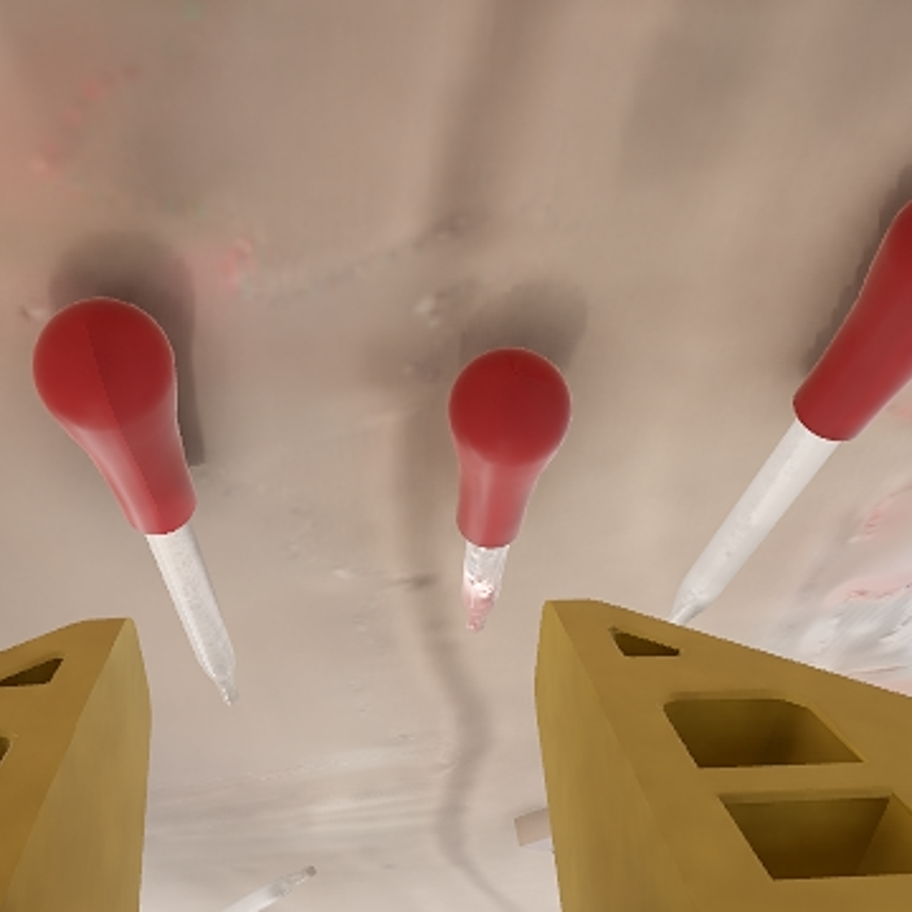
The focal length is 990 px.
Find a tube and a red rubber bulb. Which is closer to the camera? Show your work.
Tube: at (771, 495), depth ~ 15.2 cm
Red rubber bulb: at (492, 396), depth ~ 11.8 cm
Comparison: 11.8 < 15.2
Closer to the camera: red rubber bulb
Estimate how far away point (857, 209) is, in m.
0.116
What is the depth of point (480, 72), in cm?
9.5
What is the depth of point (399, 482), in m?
0.152
